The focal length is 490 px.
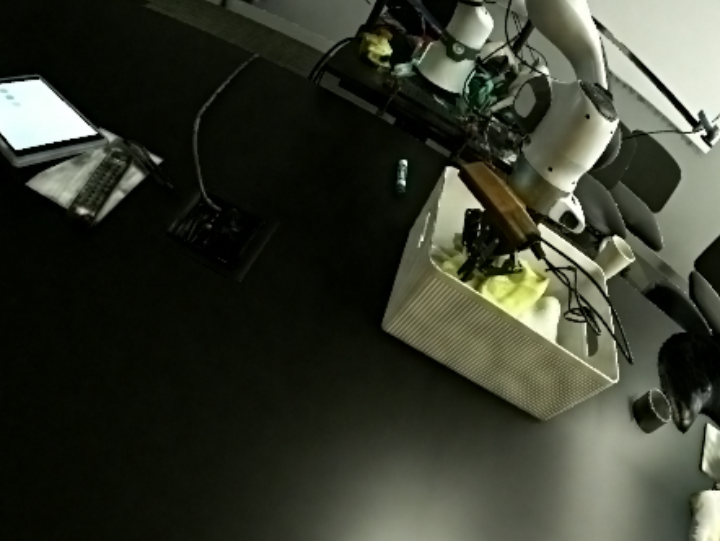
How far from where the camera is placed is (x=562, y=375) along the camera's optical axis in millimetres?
715

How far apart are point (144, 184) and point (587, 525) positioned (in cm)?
94.9

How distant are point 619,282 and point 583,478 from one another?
692 mm

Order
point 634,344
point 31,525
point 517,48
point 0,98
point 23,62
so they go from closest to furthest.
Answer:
1. point 31,525
2. point 0,98
3. point 23,62
4. point 634,344
5. point 517,48

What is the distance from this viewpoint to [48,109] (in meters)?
0.67

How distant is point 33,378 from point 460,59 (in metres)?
1.23

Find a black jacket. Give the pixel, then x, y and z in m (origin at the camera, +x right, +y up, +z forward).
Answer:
(689,388), at (0.870, -0.291, 1.066)

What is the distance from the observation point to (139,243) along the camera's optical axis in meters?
0.66

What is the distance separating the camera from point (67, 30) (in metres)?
0.92

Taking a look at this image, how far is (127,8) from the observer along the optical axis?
1.09 m

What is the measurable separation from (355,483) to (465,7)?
1140 mm

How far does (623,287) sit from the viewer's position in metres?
1.28

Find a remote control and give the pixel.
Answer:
(98, 186)

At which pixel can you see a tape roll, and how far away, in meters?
[649,419], 0.924 meters

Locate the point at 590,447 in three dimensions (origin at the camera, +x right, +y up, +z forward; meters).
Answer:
(0.451, -0.325, 0.834)

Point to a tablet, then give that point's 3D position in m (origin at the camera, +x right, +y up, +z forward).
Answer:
(25, 134), at (-0.493, 0.211, 0.597)

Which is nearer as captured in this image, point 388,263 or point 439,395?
point 439,395

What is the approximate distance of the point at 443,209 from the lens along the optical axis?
91.5 centimetres

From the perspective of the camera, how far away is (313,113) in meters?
1.09

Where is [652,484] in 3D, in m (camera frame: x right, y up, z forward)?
(0.640, -0.435, 0.858)

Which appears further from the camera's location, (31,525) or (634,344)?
(634,344)
